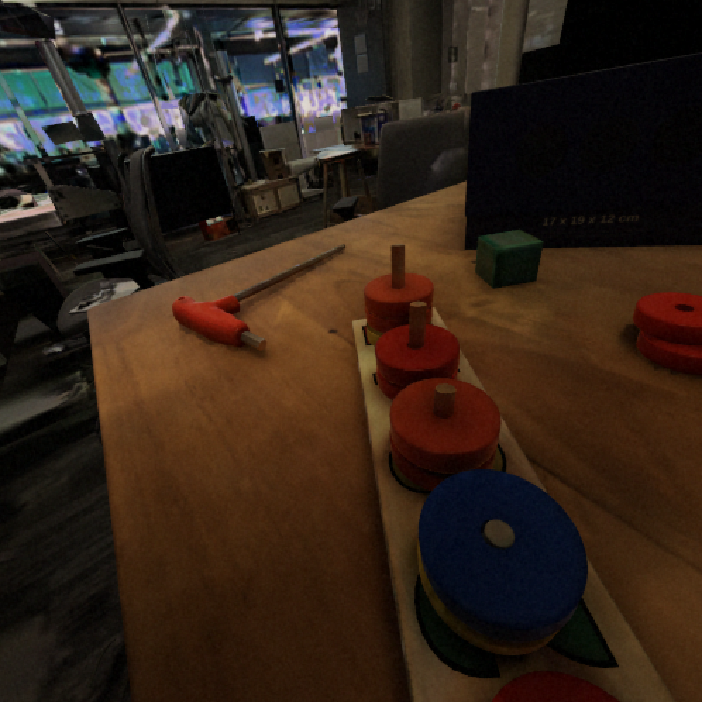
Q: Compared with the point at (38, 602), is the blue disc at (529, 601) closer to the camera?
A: Yes.
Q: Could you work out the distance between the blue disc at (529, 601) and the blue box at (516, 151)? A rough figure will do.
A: Approximately 30cm.
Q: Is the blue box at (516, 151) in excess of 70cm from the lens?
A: No.
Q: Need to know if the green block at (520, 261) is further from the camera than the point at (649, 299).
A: Yes.
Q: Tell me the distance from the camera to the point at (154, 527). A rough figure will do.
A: Approximately 13cm.
